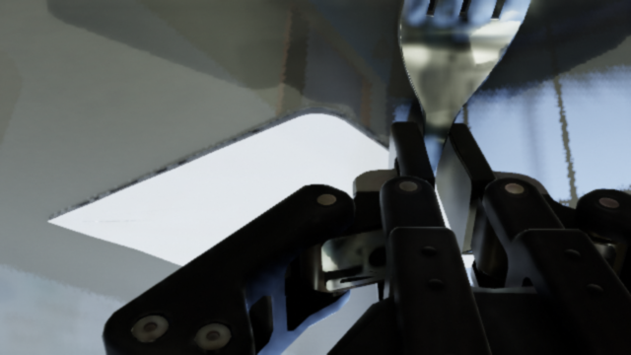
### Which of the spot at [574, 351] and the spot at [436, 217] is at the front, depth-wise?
spot at [574, 351]

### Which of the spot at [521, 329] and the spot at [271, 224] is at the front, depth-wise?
spot at [521, 329]

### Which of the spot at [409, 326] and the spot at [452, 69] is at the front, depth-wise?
spot at [409, 326]

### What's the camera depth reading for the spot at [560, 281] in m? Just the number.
0.091

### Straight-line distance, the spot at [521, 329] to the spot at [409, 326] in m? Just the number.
0.021

